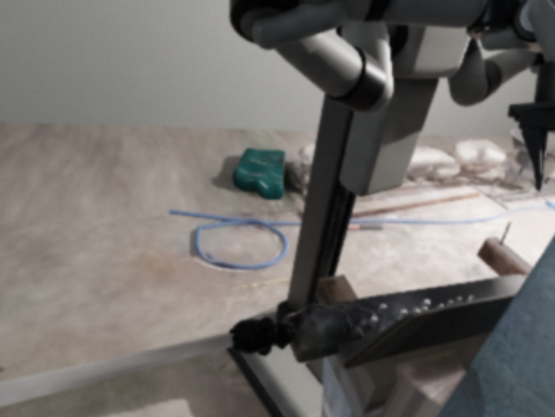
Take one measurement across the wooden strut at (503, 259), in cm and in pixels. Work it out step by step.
Actual span ≈ 5.3 cm
Endpoints: (494, 271), (512, 249)
Span in the image = √((512 − 494)² + (271 − 249)²) = 28 px
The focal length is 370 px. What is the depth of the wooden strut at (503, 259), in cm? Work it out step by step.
Distance from the camera = focal length × actual span / span in the image = 370 × 5.3 / 28 = 70.0 cm
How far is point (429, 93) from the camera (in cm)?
81.2
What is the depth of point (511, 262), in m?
0.69
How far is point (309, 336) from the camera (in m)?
0.33
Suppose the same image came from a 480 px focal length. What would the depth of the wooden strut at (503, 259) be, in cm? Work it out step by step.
Distance from the camera = focal length × actual span / span in the image = 480 × 5.3 / 28 = 90.9 cm
